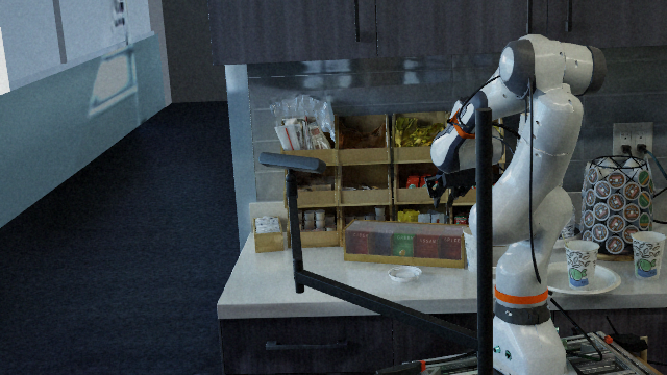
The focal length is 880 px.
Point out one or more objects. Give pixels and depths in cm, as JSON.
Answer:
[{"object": "wooden tea box", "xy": [385, 235], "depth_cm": 252.6}, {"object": "coffee pod holder", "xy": [597, 193], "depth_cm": 244.3}, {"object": "wrapped cutlery packs", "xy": [299, 136], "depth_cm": 264.4}, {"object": "paper cup", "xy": [583, 272], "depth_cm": 225.6}, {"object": "white lid", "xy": [400, 276], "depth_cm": 244.2}]

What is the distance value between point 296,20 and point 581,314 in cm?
108.0

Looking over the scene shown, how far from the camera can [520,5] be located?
91.12 inches

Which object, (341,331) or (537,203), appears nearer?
(537,203)

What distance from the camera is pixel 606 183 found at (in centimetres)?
242.4

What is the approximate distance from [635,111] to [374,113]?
0.81 meters

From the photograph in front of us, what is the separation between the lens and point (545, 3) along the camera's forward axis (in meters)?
2.31

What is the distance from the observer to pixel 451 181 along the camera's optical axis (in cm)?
219.1

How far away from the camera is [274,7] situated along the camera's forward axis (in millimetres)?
2352

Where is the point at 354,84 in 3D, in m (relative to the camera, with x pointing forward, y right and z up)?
(2.755, 0.067, 0.323)

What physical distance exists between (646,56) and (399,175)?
0.84 m

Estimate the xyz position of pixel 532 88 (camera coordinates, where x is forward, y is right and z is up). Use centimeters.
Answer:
(171.4, 38.8, 19.5)

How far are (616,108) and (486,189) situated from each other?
1506 millimetres

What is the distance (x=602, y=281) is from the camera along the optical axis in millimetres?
2328

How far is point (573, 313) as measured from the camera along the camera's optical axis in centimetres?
228.2

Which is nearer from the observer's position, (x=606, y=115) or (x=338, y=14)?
(x=338, y=14)

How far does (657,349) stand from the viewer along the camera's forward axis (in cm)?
229.5

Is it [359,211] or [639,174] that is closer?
[639,174]
